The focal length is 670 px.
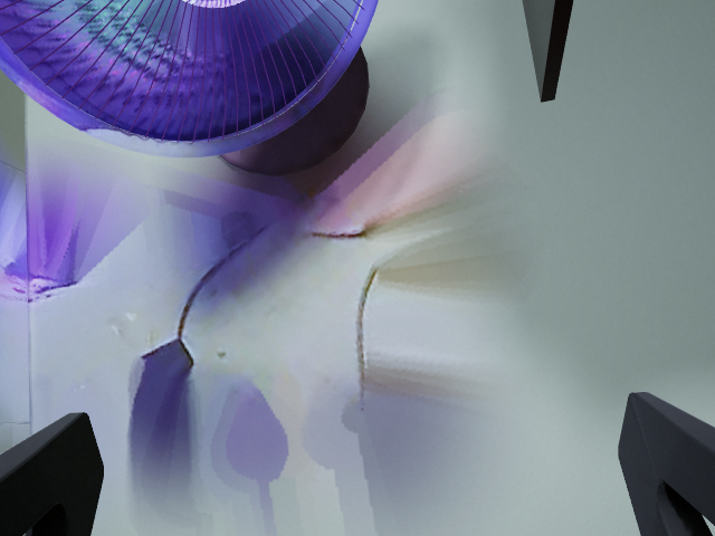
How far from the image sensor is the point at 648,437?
0.10m

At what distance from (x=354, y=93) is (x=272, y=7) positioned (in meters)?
0.29

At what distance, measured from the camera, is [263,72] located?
27.96 inches

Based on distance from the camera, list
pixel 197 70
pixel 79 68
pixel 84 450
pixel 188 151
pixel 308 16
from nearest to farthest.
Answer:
1. pixel 84 450
2. pixel 79 68
3. pixel 188 151
4. pixel 197 70
5. pixel 308 16

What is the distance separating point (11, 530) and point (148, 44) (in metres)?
0.63

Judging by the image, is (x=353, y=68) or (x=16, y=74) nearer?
(x=16, y=74)

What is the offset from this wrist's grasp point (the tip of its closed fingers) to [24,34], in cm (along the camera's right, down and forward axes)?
(-27.2, -21.8, 43.3)

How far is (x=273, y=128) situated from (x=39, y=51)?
0.730 ft

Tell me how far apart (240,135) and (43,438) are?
1.959 feet

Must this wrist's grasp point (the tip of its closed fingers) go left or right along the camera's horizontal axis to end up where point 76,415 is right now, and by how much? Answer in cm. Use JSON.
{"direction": "left", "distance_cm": 4.5}

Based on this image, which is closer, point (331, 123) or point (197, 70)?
point (197, 70)

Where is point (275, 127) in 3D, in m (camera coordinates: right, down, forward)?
(-0.084, -0.143, 0.688)

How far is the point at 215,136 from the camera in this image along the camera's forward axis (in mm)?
675

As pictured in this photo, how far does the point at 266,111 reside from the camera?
0.71m

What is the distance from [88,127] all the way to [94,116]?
0.099 feet

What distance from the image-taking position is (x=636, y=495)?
10.9 centimetres

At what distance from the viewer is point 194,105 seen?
0.67m

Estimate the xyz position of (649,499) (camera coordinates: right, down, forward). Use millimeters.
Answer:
(45, 36, 104)

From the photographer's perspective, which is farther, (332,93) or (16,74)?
(332,93)

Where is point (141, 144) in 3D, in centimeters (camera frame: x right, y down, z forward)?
(-19.4, -11.1, 60.2)

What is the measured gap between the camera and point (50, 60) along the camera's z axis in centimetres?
56.7

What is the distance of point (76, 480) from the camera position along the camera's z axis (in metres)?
0.11

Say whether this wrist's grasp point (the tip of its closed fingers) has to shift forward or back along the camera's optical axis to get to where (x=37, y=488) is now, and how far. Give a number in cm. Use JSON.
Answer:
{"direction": "back", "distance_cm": 2.1}

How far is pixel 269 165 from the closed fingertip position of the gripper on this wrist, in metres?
0.91

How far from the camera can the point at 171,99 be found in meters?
0.66

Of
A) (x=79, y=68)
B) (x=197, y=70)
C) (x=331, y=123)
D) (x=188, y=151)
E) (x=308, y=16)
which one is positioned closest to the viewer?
(x=79, y=68)

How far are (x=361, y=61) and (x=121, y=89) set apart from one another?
0.46m
